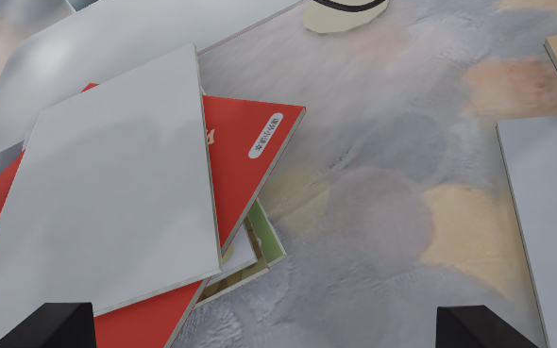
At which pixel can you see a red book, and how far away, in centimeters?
[235,154], 21.3 centimeters

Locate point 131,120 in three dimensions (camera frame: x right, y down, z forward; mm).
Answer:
(-112, -41, 263)

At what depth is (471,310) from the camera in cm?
7.0

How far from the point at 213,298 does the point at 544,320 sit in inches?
5.26

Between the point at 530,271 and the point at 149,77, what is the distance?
282 mm

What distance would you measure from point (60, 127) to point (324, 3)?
24.1 centimetres

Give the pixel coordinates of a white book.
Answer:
[88,223]

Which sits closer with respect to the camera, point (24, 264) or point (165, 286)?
point (165, 286)

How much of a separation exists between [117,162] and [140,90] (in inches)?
3.13

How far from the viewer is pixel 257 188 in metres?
0.19

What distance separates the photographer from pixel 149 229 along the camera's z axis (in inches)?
7.54

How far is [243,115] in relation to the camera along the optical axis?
23.3 cm

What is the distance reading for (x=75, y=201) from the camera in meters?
0.23

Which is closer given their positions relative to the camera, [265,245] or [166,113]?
[265,245]

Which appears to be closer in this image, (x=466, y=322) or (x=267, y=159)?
(x=466, y=322)

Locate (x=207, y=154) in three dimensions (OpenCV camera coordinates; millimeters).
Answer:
(-45, -13, 217)

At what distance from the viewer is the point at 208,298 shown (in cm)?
17.5

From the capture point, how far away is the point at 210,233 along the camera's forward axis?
178 millimetres

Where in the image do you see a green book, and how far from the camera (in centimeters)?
(261,227), 19.4 centimeters

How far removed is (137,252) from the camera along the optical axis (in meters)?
0.18
